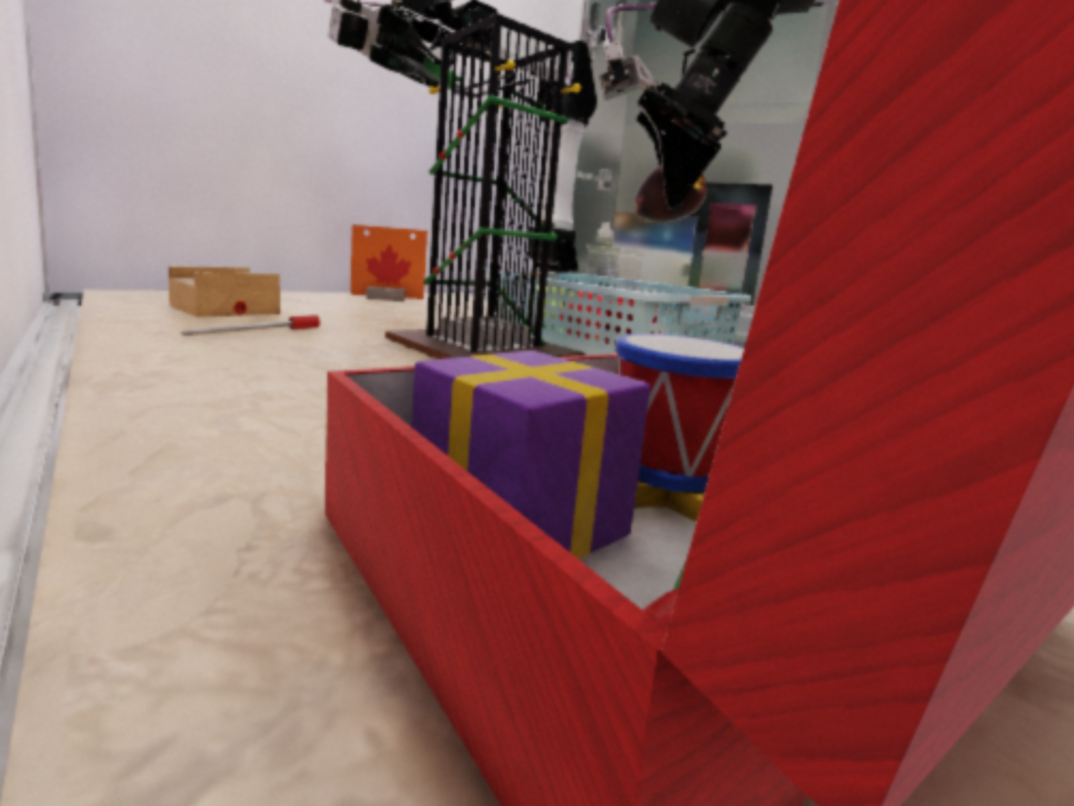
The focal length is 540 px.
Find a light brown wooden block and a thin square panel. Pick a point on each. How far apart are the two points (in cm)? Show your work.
Light brown wooden block: at (244, 287), depth ≈ 71.7 cm
Thin square panel: at (401, 270), depth ≈ 102.7 cm
Offset in the image plane ≈ 16.6 cm
Depth offset = 102.7 - 71.7 = 31.0 cm
Distance = √(offset in the image plane² + depth offset²) = √(16.6² + 31.0²) = 35.2 cm
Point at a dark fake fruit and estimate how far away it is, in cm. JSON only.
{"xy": [651, 208], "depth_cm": 63.6}
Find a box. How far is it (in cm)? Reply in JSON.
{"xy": [953, 291], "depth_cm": 4.9}
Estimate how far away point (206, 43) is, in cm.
91.1
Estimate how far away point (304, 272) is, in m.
1.078
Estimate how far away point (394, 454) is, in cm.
16.3
